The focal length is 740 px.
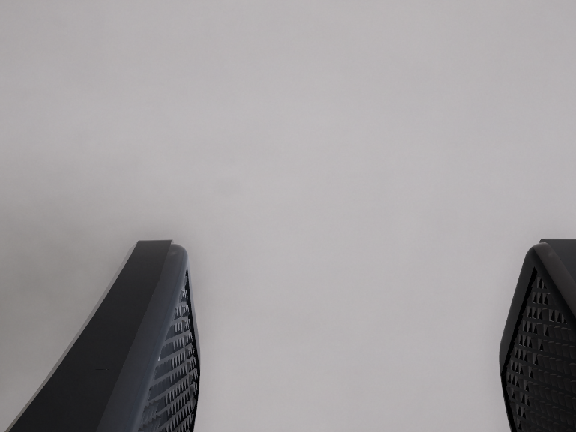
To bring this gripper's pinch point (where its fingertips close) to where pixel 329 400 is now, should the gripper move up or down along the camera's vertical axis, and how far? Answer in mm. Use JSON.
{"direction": "down", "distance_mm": 24}

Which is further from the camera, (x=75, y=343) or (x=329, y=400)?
(x=329, y=400)

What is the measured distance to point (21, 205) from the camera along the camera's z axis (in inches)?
4.92

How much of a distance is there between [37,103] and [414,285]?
7.2 centimetres

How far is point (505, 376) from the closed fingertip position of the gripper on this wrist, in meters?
0.02

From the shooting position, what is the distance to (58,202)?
12.5 centimetres

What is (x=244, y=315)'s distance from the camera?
0.435 ft

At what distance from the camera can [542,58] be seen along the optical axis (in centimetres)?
12.5

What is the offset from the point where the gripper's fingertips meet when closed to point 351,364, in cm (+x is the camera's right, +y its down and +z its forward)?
(0.4, 1.7, 4.5)

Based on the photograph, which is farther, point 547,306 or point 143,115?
point 143,115

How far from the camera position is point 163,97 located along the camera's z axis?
0.12 metres

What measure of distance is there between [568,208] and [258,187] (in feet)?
0.18

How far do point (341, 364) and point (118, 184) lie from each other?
0.05m

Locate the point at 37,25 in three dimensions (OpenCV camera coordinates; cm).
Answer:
(-4.0, -3.1, 11.8)

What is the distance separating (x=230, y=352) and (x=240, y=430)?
16 millimetres

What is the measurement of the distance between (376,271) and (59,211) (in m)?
0.06

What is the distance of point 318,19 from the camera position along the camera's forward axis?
4.77 inches

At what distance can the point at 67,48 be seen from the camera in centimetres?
12.0

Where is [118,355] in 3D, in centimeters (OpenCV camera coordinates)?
(-1.6, 1.3, 6.8)

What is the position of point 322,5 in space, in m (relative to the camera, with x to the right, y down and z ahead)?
(0.006, -0.035, 0.121)

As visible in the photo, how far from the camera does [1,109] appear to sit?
12.1 cm

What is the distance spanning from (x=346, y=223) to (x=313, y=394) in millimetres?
33

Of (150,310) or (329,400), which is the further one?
(329,400)

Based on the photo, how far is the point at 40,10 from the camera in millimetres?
118

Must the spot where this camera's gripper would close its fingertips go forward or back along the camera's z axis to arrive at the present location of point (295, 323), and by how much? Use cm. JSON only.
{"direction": "forward", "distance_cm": 4.2}
